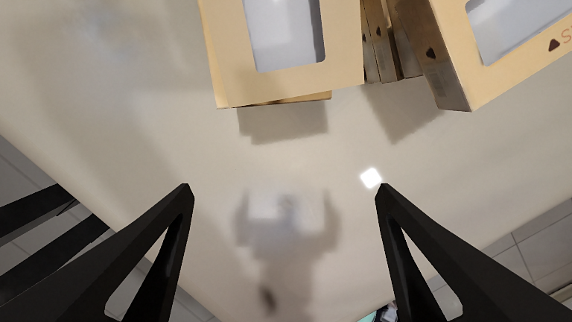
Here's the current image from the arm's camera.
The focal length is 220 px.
- remaining fingertip advance to the point at (186, 7)? I need it in cm. Just the number.
= 23.1
- Is the point at (299, 185) still farther away than 30 centimetres along the line the tool tip is pointing? True or false?
= false
- With a tolerance of 5 centimetres, is the gripper pointed at the point at (186, 7)? True or false?
= false
- how much further forward from the gripper tips to the point at (125, 174)
I need it in cm. Just the number.
= 13.6
- In which direction and by how much should the end effector translate sideways to align with the point at (299, 185)? I need it in cm.
= right: 2.0
- For the point at (125, 174), what's the left/right correction for the gripper? I need it in cm.
= left: 22.2
